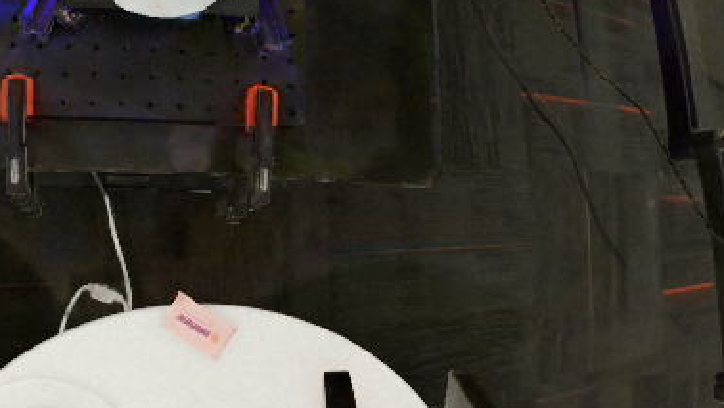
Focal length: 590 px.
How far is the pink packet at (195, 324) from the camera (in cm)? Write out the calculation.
Real span: about 6.0 cm
Endpoints: (170, 308), (225, 344)
Span in pixels = sqrt((225 - 170)^2 + (344 - 308)^2) = 66 px
Depth = focal length * real span / span in pixels = 590 * 6.0 / 66 = 53.6 cm
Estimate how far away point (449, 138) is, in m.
1.487
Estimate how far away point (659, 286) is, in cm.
178.8
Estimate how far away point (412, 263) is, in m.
1.440
